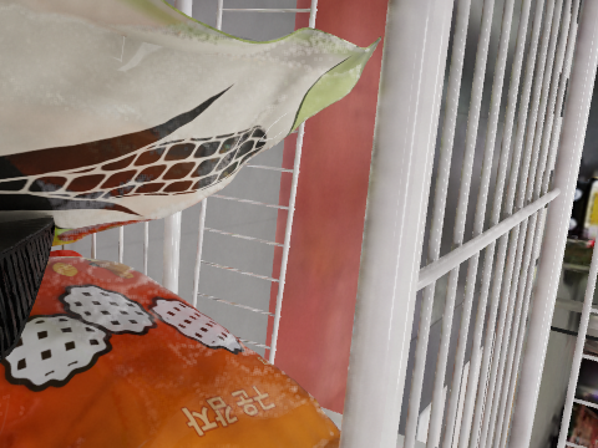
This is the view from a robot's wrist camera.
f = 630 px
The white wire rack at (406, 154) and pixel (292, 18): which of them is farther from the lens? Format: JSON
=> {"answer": "pixel (292, 18)"}
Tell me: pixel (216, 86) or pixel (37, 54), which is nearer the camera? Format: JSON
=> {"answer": "pixel (37, 54)"}
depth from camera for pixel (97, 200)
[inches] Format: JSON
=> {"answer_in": 7.3}
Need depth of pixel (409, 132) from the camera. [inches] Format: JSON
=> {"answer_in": 4.7}
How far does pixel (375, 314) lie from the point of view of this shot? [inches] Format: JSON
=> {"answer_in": 5.0}
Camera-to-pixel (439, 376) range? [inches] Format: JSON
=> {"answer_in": 7.3}
